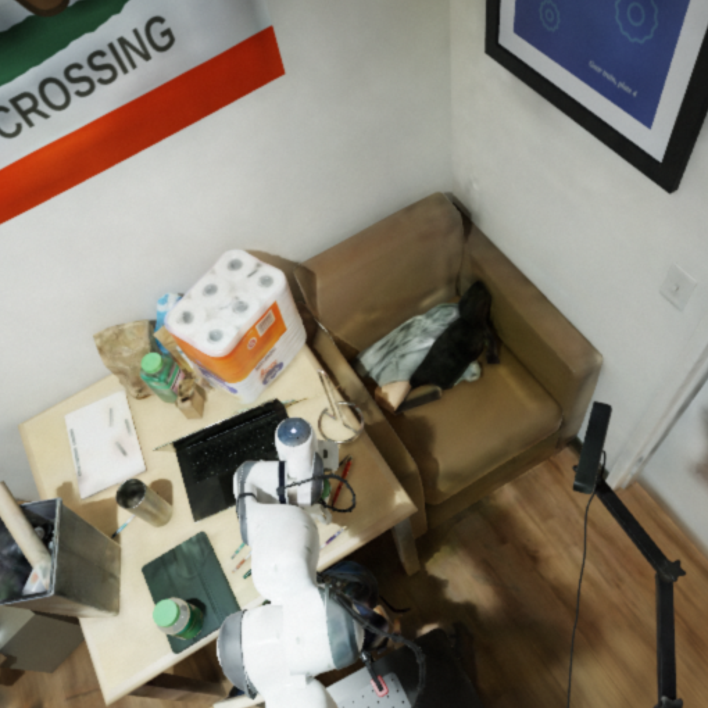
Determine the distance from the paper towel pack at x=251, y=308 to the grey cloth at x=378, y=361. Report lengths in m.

0.61 metres

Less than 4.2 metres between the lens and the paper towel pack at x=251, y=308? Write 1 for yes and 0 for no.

1

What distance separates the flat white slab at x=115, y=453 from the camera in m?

1.88 metres

